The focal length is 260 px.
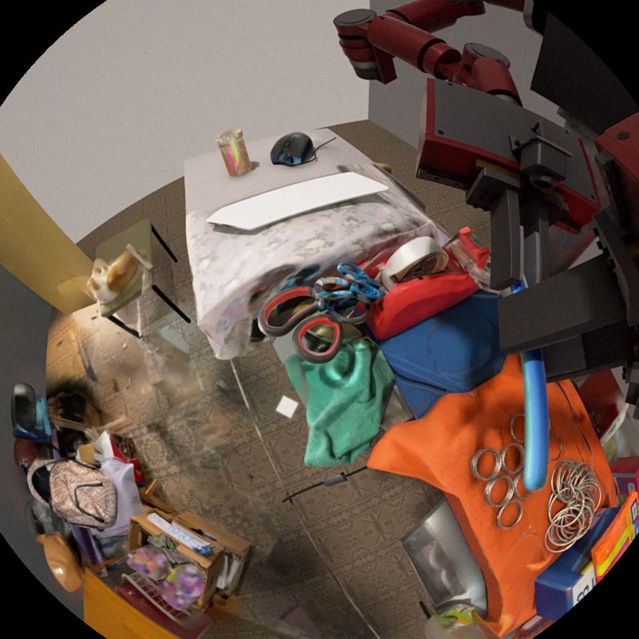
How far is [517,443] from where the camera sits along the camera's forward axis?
21.2cm

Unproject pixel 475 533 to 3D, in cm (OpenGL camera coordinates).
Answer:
(16.6, -22.8, -18.0)

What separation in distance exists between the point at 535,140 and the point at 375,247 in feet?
0.707

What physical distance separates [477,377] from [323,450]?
0.721 ft

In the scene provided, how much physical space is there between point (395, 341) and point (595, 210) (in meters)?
0.274

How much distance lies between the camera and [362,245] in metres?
0.286

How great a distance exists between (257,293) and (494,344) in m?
0.332

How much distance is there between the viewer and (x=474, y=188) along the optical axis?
5.45 inches

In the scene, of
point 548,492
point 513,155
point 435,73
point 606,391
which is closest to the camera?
point 513,155

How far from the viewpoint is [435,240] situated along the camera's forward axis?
37.9 cm

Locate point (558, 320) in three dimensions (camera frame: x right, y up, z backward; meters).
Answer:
(0.097, 0.000, -0.076)

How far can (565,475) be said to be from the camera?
188 mm

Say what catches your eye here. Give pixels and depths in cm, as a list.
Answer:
- slender blue cylinder (532, 364): 9.6 cm
- red tape dispenser (420, 280): 27.5 cm
- flat white panel (289, 198): 32.6 cm
- green rag (354, 374): 28.5 cm

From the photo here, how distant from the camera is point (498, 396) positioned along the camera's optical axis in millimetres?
267

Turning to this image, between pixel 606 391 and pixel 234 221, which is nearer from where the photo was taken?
pixel 234 221

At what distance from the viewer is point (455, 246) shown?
319 mm

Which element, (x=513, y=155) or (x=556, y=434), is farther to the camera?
(x=556, y=434)

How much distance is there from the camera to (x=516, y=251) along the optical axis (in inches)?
4.68
